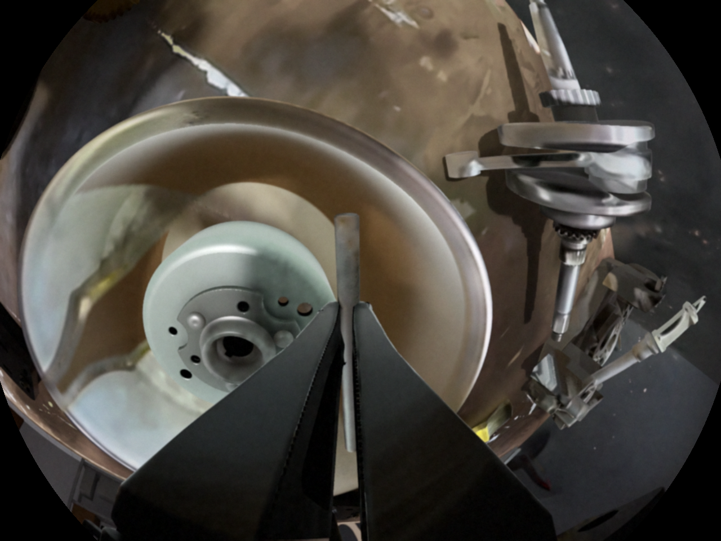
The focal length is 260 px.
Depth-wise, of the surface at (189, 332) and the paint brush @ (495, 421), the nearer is the surface at (189, 332).
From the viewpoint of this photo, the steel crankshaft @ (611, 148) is 0.067 m away.
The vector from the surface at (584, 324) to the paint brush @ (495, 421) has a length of 0.181 m.
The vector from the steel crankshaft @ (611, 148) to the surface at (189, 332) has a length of 0.208 m.
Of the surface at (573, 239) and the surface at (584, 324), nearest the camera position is the surface at (573, 239).
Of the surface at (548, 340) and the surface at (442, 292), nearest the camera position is the surface at (442, 292).
